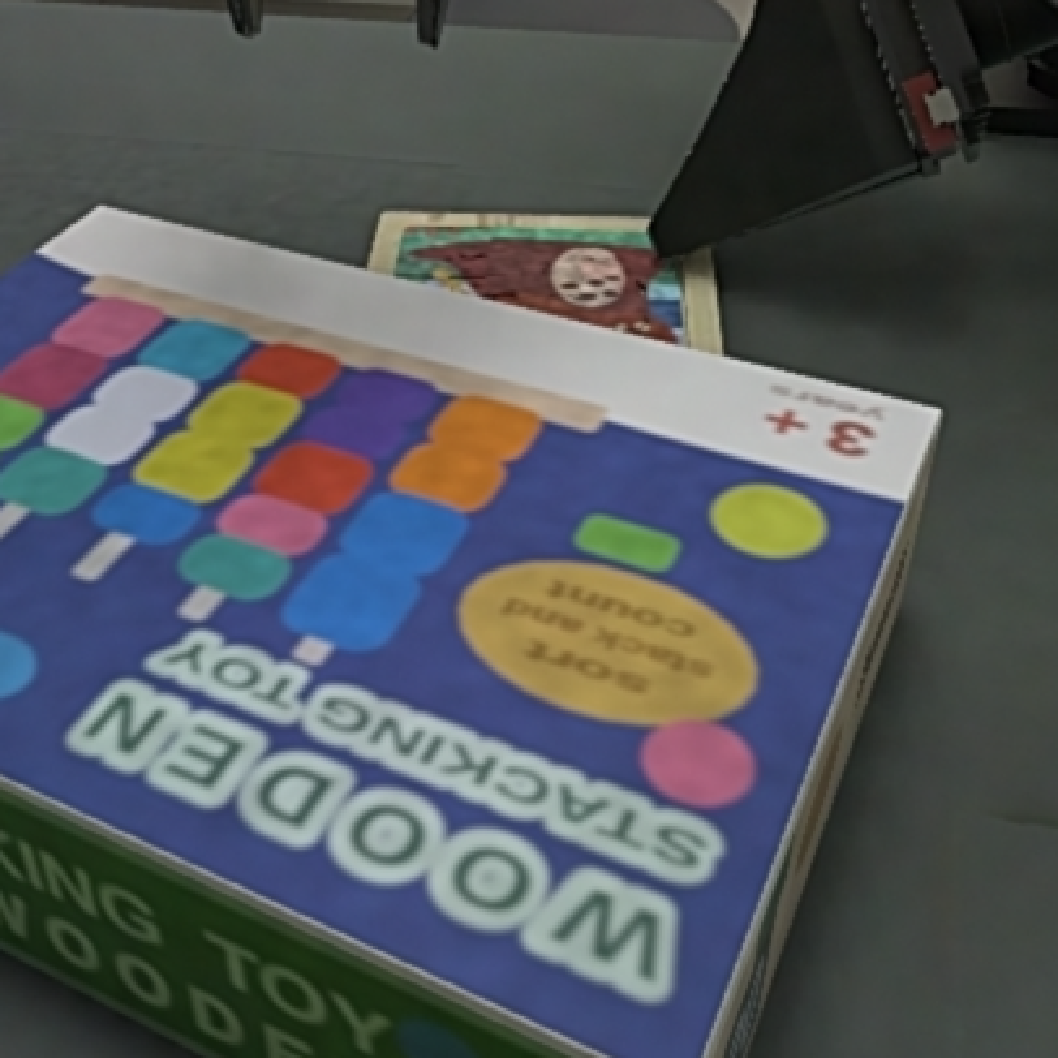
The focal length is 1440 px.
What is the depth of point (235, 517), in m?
0.284
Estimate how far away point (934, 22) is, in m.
0.388
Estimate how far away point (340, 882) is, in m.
0.214
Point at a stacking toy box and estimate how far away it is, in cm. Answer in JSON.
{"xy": [248, 540], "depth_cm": 27.8}
